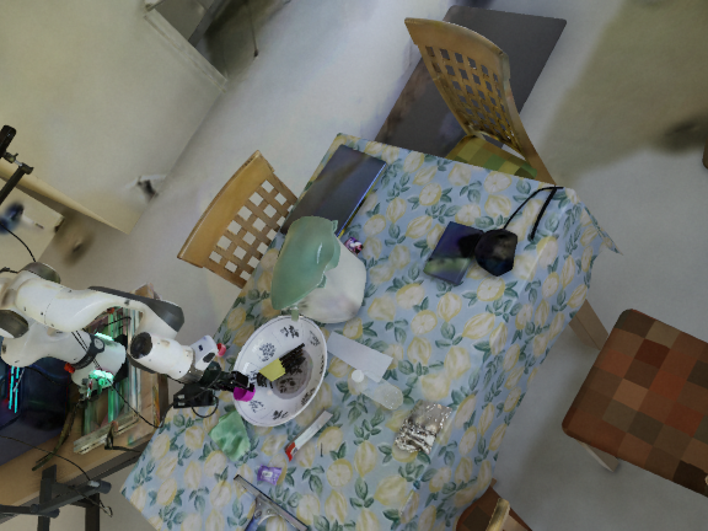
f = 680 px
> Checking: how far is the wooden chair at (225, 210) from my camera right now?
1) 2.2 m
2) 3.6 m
1) 2.2 m
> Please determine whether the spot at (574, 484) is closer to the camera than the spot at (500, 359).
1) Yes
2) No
2) No
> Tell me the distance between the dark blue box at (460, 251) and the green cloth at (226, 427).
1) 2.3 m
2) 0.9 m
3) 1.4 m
2) 0.9 m
